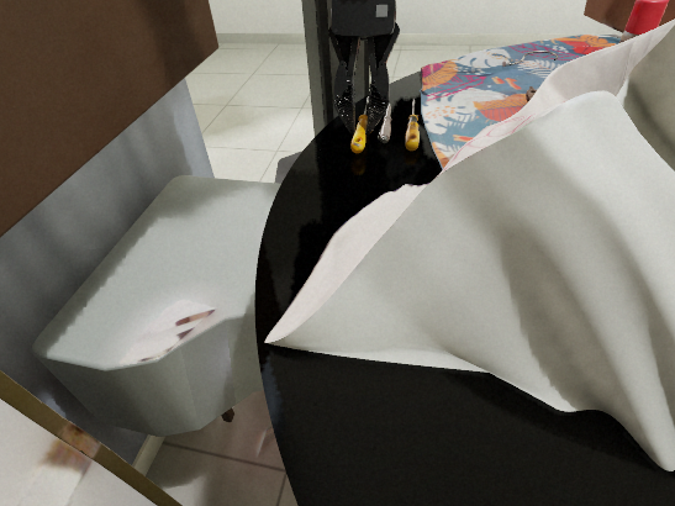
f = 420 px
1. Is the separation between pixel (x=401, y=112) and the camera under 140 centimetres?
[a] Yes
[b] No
[a] Yes
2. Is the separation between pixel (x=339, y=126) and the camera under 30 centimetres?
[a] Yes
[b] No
[b] No
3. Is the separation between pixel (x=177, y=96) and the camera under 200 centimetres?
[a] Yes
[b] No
[a] Yes
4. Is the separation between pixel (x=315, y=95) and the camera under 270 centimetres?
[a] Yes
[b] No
[a] Yes
